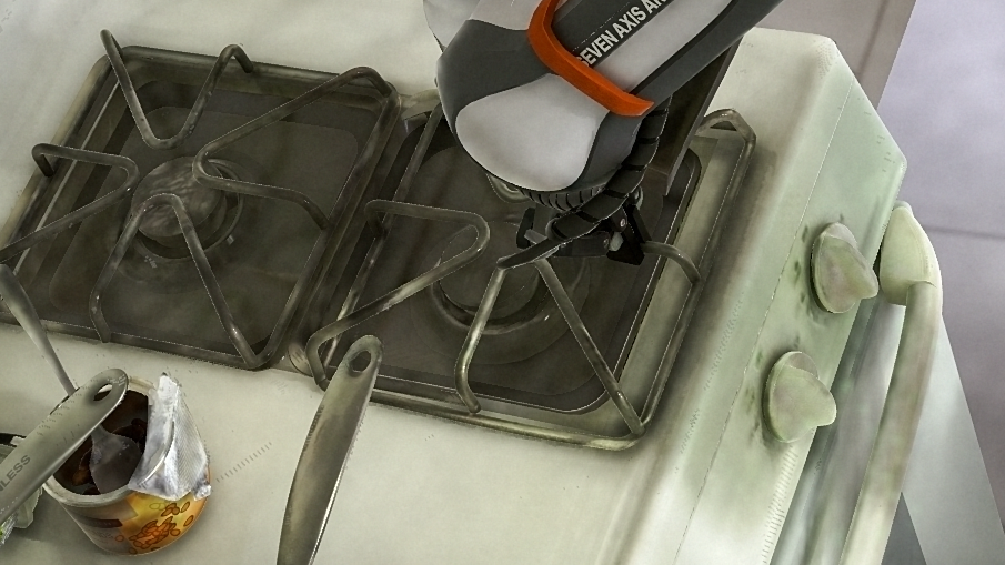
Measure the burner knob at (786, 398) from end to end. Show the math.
True span: about 3.8 cm
Edges: (761, 411), (821, 382)
Span in the image = sqrt((821 - 761)^2 + (411 - 382)^2) = 67 px
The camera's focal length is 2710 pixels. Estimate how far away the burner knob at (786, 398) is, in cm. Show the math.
Depth = focal length * true span / span in the image = 2710 * 3.8 / 67 = 153.7 cm
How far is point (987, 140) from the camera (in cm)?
267.8
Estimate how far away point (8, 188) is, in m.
1.754
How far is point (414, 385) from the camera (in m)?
1.567
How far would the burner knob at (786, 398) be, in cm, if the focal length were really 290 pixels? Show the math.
Depth = focal length * true span / span in the image = 290 * 3.8 / 67 = 16.4 cm
